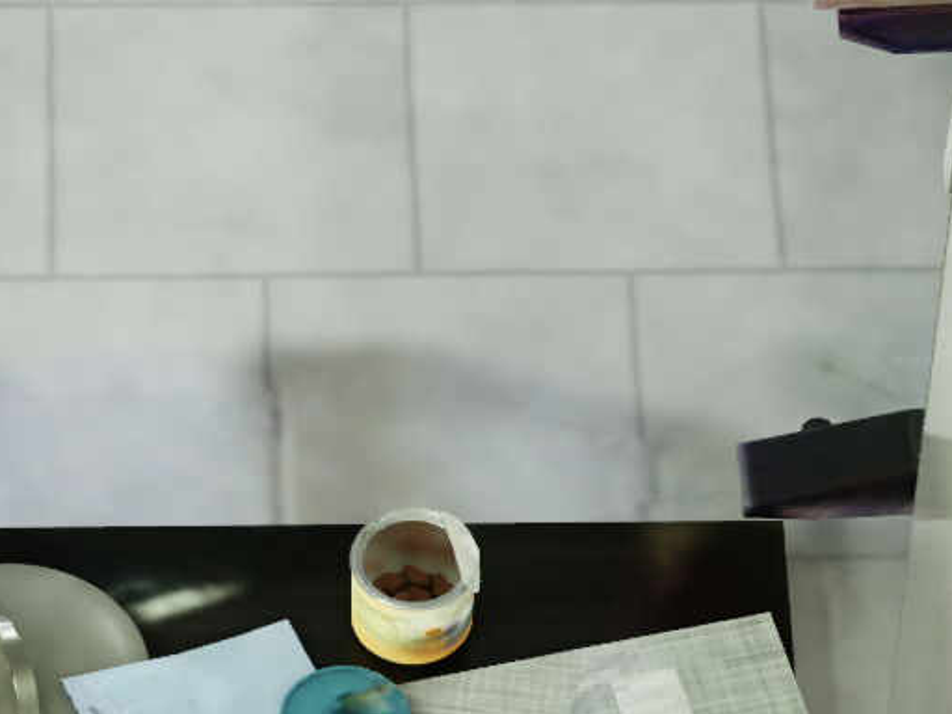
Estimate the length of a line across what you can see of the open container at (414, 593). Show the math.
True size ≈ 10.5 cm
Endpoints: (414, 508), (414, 665)
Size in pixels = 665 - 508 = 157 px
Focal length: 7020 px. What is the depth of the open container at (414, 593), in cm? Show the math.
Depth = focal length × true size / size in pixels = 7020 × 10.5 / 157 = 469.5 cm
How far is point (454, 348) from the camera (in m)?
5.821
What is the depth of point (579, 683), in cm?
468.7
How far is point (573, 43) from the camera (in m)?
6.037
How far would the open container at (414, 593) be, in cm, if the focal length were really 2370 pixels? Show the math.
Depth = focal length × true size / size in pixels = 2370 × 10.5 / 157 = 158.5 cm
